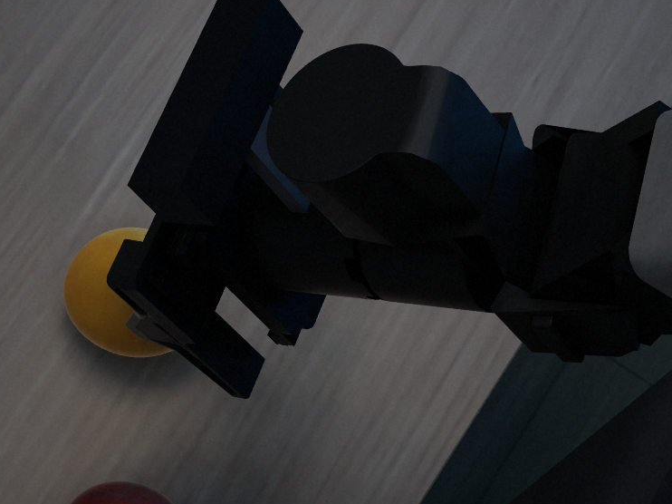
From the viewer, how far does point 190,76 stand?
22.71 inches

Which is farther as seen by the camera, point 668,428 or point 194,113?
point 668,428

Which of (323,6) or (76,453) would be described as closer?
(76,453)

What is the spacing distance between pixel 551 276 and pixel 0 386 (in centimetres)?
37.6

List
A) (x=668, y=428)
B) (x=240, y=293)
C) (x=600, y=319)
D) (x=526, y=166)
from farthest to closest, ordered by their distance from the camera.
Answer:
(x=668, y=428) > (x=240, y=293) > (x=526, y=166) > (x=600, y=319)

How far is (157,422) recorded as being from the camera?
0.818 m

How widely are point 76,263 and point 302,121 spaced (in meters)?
0.285

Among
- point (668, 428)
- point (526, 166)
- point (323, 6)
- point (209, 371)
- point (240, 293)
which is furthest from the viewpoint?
point (323, 6)

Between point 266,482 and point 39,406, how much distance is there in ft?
0.416

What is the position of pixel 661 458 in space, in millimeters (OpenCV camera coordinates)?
(162, 102, 763)

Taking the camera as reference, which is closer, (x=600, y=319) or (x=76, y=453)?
(x=600, y=319)

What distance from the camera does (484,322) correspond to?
0.864 m

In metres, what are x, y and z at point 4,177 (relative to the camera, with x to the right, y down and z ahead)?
(-0.185, -0.042, 0.855)

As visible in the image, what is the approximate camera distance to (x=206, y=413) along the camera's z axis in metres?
0.823

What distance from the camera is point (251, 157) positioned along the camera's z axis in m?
0.585

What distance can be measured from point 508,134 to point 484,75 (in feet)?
1.224

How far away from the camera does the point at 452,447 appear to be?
0.835 meters

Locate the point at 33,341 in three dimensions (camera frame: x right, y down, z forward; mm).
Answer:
(-163, 48, 824)

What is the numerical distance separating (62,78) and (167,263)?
0.966 feet

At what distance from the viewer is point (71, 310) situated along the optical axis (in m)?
0.794

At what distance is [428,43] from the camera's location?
0.922 metres

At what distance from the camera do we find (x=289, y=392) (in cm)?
83.4

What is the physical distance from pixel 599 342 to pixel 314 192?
11.8 cm
